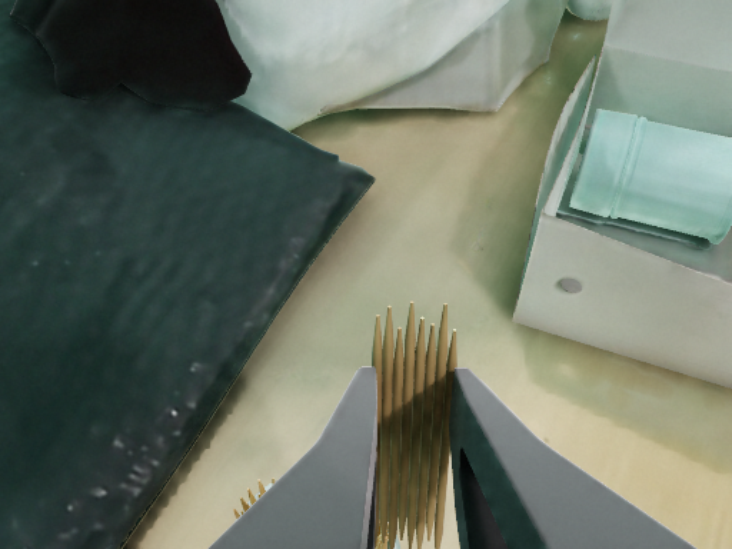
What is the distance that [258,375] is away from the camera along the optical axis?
0.955ft

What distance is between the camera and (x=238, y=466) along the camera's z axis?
264 mm

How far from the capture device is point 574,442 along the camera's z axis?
10.57 inches

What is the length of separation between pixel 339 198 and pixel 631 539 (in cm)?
26.5

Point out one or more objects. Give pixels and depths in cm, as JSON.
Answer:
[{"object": "light turquoise holder", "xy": [646, 156], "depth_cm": 31.0}, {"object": "toothpick", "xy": [423, 453], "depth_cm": 13.9}]

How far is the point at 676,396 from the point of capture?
0.281 meters

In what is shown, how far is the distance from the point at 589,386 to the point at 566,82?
8.59 inches

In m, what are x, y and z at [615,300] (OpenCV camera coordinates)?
(0.095, 0.010, 0.270)

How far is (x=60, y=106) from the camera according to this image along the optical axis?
0.342 meters

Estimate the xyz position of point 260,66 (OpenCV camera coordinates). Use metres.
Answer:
(-0.053, -0.105, 0.358)

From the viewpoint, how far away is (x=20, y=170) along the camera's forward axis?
1.015ft

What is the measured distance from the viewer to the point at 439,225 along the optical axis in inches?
13.71

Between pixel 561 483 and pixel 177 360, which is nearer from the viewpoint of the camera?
pixel 561 483

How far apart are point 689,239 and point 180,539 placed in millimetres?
260

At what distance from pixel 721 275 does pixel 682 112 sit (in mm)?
79

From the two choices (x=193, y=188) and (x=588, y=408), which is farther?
(x=193, y=188)

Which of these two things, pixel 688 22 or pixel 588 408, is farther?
pixel 688 22

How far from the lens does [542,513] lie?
77mm
